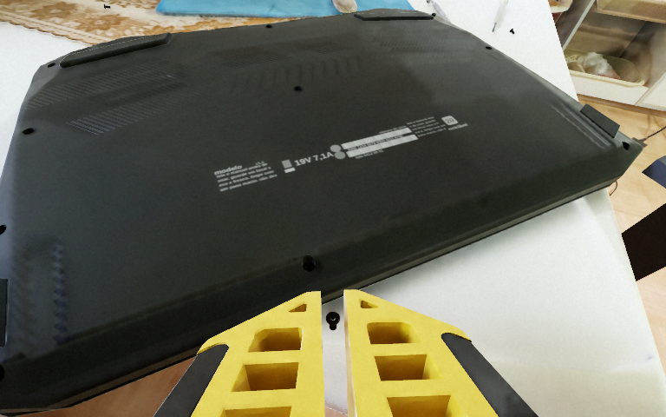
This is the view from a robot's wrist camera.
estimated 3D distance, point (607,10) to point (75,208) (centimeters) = 200.9
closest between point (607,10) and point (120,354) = point (120,354)
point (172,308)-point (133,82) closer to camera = point (172,308)
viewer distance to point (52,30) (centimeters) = 29.5
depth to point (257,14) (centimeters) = 33.6
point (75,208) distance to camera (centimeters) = 13.9
